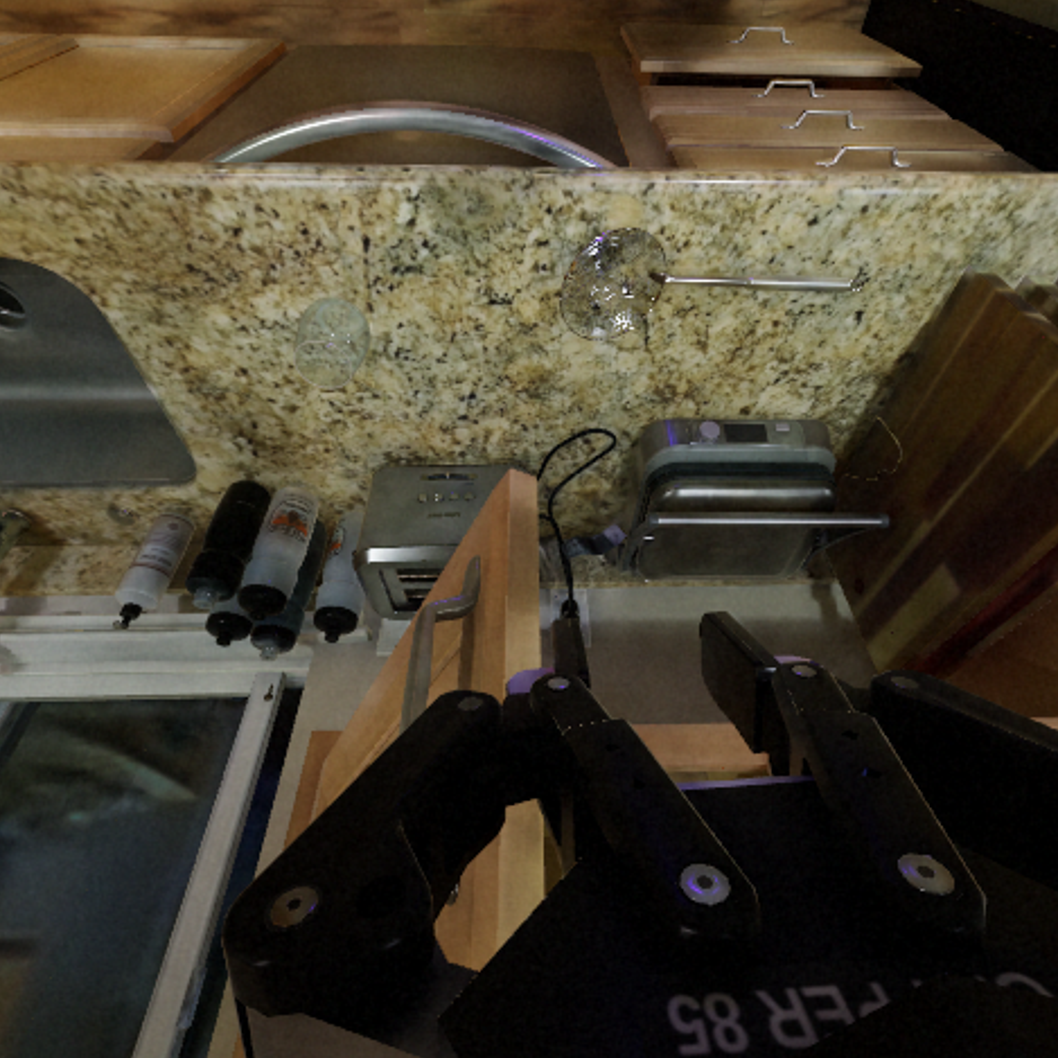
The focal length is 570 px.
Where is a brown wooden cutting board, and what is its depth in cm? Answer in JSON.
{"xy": [995, 418], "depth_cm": 66.7}
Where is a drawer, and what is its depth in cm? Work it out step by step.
Location: (804, 134)
Edge pixels: (654, 133), (974, 128)
Apparent span = √((974 − 654)² + (133 − 128)²) = 320 px
Real span ≈ 48.0 cm
Distance = focal length × real span ÷ apparent span = 570 × 48.0 ÷ 320 = 85.5 cm
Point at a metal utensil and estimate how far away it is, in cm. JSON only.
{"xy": [695, 280], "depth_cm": 69.4}
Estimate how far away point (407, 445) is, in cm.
90.5
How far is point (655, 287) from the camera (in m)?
0.71
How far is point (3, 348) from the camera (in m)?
1.02
